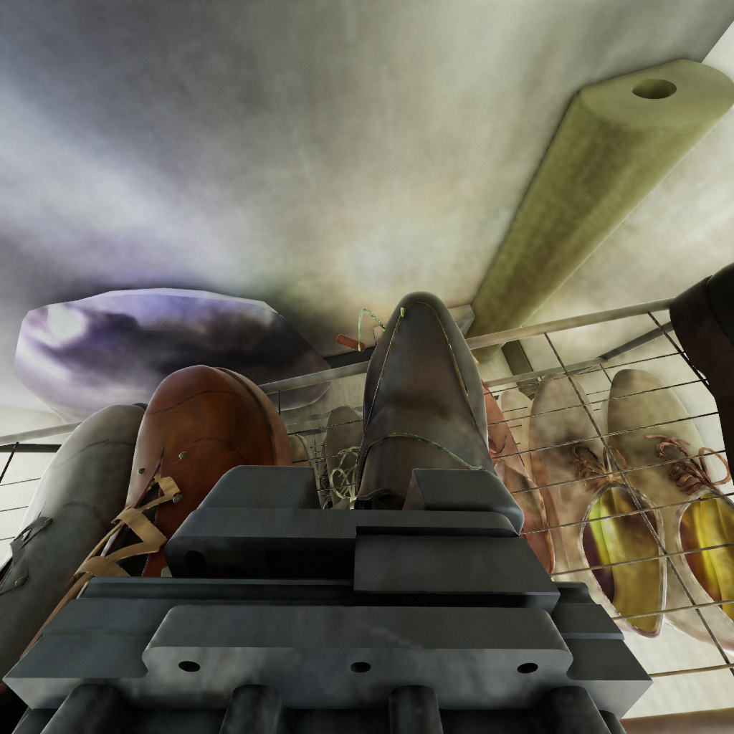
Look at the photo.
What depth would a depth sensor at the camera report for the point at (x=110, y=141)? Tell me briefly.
Approximately 22.5 cm.
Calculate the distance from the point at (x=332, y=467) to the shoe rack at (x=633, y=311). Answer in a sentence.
I get 41.0 cm.
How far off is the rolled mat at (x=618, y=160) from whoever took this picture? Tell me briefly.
Maybe 24.7 cm.
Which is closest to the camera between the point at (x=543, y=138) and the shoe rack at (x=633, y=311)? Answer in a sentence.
It's the shoe rack at (x=633, y=311).
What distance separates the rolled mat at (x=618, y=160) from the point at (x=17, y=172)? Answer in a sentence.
They're about 64.6 cm apart.
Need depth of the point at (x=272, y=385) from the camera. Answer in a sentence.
Its depth is about 25.4 cm.
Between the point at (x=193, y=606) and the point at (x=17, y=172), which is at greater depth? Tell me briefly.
Probably the point at (x=17, y=172).
